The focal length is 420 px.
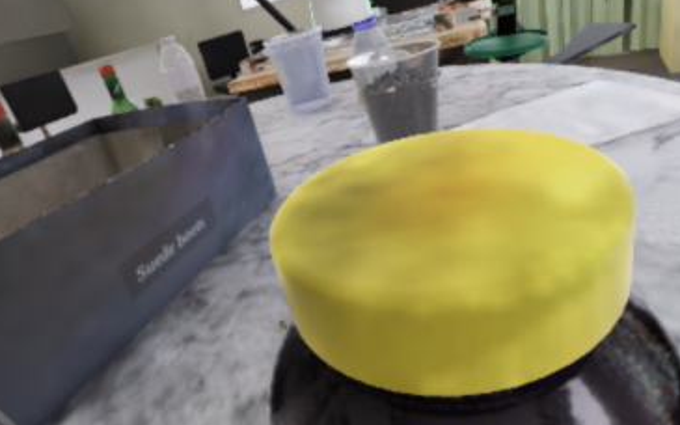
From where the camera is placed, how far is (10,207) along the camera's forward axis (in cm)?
46.0

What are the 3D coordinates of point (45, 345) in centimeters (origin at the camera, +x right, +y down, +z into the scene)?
(-18.3, 8.1, 25.8)

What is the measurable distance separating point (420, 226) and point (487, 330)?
17 mm

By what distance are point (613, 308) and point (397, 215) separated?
0.099ft

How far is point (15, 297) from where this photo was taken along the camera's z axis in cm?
24.0

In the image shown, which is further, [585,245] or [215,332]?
[215,332]

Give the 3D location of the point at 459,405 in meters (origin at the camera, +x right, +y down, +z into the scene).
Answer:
(0.016, 0.026, 0.061)

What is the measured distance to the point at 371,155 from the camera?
0.300 feet

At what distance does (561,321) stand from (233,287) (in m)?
0.316

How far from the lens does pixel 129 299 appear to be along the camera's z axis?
30.8 cm

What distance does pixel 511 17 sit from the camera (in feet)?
1.586

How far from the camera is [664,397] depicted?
6.6 centimetres

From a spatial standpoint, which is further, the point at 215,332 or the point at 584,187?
the point at 215,332

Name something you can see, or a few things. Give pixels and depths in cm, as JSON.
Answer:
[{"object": "green lid", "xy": [535, 38], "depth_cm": 45.7}, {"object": "clear water bottle", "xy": [176, 60], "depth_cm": 74.8}, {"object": "grey cup", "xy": [395, 92], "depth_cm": 40.1}, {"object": "translucent plastic container", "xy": [306, 58], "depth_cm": 72.4}, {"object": "dark grey storage box", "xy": [51, 228], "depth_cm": 25.0}]

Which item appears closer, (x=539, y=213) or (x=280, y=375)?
(x=539, y=213)

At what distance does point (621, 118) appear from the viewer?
437 millimetres

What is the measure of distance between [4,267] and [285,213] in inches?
9.52

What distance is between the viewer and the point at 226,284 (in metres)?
0.350
